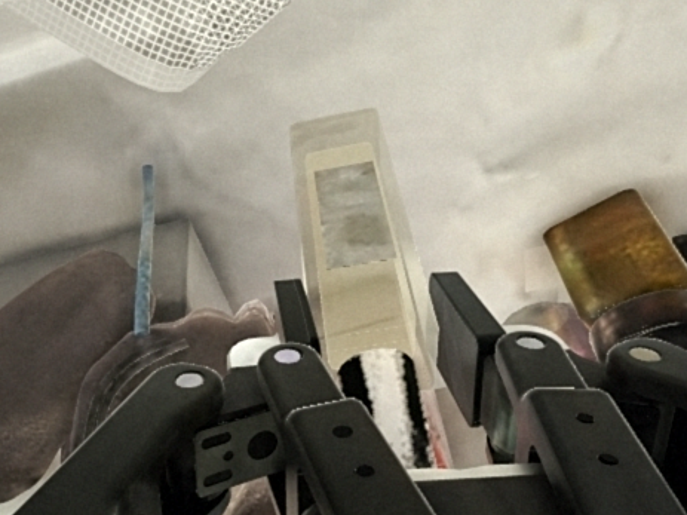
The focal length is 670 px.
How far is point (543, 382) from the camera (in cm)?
11.2
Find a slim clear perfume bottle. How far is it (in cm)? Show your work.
Pixel: (376, 304)
Edge pixels: (302, 271), (415, 243)
Size in pixels = √((415 - 302)² + (271 - 243)²) = 116 px
Real size ≈ 2.8 cm
Depth = focal length · real size / size in pixels = 670 · 2.8 / 116 = 16.2 cm
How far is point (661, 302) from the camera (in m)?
0.250
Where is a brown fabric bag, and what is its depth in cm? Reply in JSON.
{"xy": [24, 358], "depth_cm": 22.2}
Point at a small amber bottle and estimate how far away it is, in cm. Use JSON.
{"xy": [615, 261], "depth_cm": 27.0}
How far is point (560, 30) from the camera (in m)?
0.228
